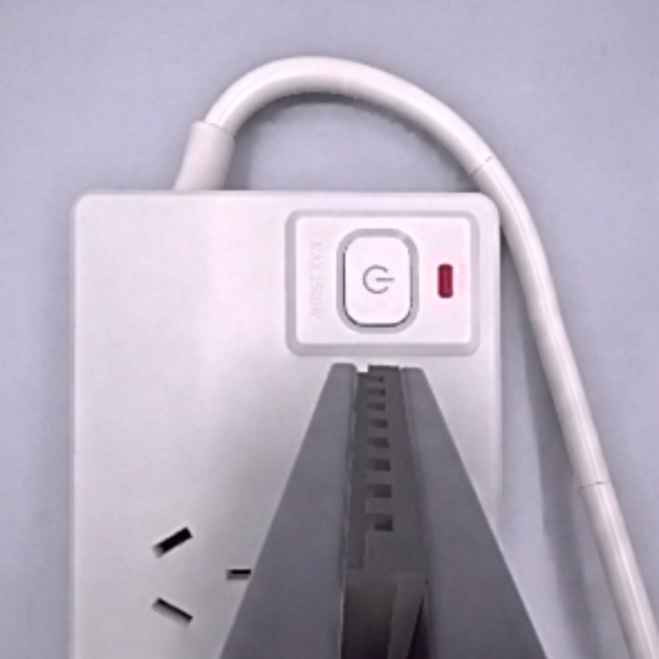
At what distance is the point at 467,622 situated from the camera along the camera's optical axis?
0.088 ft

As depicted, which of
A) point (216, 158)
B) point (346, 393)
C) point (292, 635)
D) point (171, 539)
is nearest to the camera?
point (292, 635)

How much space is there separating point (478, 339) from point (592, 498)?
1.75 inches

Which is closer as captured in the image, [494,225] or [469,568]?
[469,568]

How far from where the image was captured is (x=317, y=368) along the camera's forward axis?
106 mm

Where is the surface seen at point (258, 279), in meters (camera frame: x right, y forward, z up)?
(-0.014, 0.110, 0.009)

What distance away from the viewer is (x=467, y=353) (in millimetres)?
105

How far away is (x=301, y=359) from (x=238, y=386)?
0.54 inches

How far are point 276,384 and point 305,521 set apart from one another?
0.232 feet

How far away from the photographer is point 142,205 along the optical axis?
11.4 centimetres

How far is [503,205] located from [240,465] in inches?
3.39

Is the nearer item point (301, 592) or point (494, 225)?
point (301, 592)

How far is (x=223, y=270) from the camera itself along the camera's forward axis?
11.1 centimetres

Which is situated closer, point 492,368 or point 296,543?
point 296,543

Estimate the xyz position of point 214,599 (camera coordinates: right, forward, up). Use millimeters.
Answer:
(-23, 98, -54)

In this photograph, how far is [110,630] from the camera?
0.320 feet

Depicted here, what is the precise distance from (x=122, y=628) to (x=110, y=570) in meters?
0.01

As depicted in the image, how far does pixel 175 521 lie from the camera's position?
0.332 ft

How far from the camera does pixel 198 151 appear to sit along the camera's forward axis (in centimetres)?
12.9

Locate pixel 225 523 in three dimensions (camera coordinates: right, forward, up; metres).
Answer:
(-0.021, 0.101, -0.039)

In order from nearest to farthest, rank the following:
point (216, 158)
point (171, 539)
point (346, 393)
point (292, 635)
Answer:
point (292, 635) < point (346, 393) < point (171, 539) < point (216, 158)

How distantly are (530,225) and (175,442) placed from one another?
0.09 m

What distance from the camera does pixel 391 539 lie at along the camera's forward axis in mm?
34
